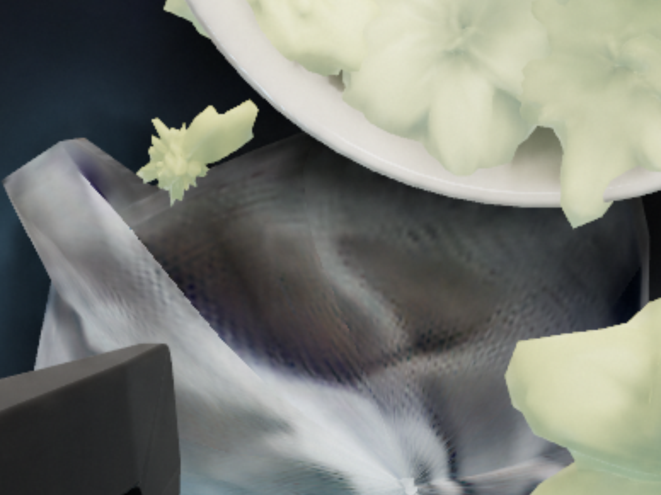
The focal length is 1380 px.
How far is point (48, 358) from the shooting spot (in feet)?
0.95

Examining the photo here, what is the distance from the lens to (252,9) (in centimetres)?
23.2

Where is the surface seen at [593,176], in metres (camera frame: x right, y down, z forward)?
(0.043, -0.012, 0.223)

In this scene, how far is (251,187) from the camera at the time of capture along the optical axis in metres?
0.26

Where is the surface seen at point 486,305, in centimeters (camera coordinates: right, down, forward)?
(2.8, 1.1, 25.1)

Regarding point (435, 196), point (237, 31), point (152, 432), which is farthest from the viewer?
point (435, 196)

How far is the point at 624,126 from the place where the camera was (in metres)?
0.23

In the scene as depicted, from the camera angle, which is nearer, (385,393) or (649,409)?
(649,409)

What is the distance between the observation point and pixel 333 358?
259 mm

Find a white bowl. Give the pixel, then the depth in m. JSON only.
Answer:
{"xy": [350, 126], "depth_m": 0.227}

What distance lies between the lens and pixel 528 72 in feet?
0.75

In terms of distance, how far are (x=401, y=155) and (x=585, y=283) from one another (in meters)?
0.05

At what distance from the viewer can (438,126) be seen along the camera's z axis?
0.23m

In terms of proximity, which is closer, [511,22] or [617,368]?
[617,368]

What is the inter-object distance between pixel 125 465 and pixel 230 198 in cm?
16.2

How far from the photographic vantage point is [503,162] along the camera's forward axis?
23.2 cm

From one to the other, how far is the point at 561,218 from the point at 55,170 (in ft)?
0.32

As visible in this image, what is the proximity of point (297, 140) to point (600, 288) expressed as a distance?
65 millimetres
